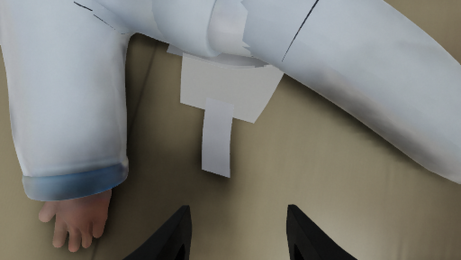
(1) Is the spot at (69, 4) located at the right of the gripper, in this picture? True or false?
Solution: False.
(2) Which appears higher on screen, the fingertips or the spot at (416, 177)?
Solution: The spot at (416, 177).
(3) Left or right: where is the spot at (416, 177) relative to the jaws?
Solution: right
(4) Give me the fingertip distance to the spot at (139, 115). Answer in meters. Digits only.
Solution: 0.125
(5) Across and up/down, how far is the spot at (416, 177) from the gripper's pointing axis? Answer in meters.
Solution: 0.127 to the right, then 0.028 down
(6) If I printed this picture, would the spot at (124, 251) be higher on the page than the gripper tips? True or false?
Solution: False.
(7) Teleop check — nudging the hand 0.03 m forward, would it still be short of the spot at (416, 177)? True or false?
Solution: True.
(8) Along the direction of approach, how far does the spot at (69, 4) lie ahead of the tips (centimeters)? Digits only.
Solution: 6.6
